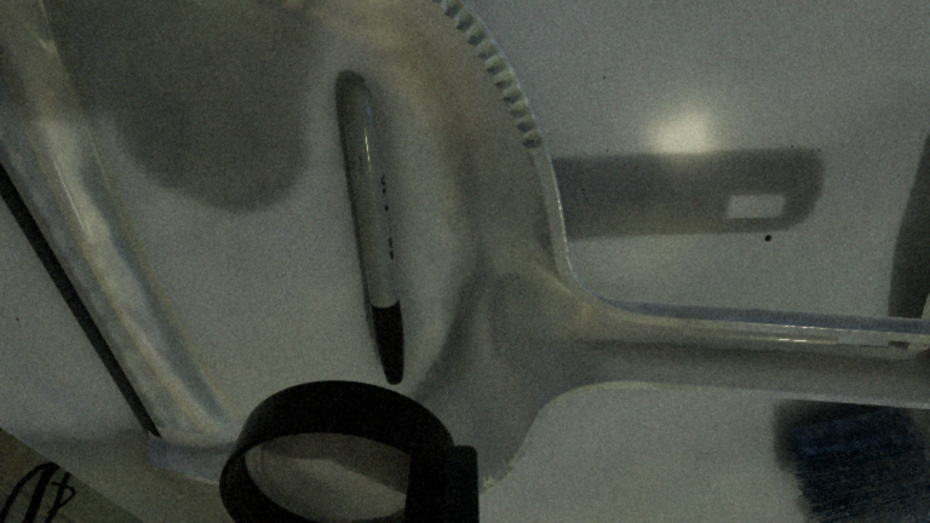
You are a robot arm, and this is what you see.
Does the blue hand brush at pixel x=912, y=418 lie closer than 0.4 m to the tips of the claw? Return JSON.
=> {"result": true}
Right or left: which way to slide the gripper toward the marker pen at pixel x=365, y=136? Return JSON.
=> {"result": "left"}
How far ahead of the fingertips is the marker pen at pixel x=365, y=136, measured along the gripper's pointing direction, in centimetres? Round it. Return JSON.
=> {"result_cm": 9}
